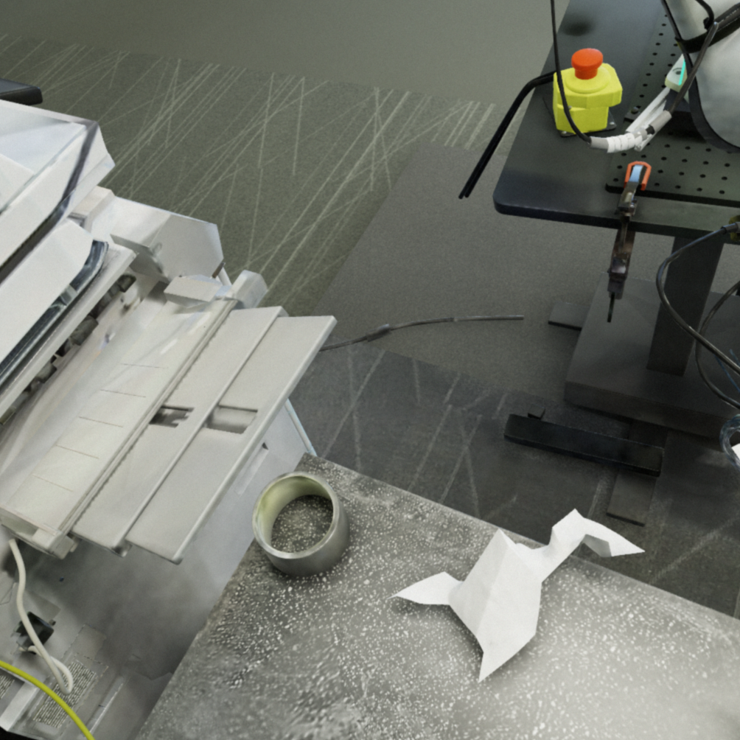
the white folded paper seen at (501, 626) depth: 570 mm
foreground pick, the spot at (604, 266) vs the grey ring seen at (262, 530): The grey ring seen at (262, 530)
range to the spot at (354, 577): 656 mm
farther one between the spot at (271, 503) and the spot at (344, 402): The spot at (344, 402)
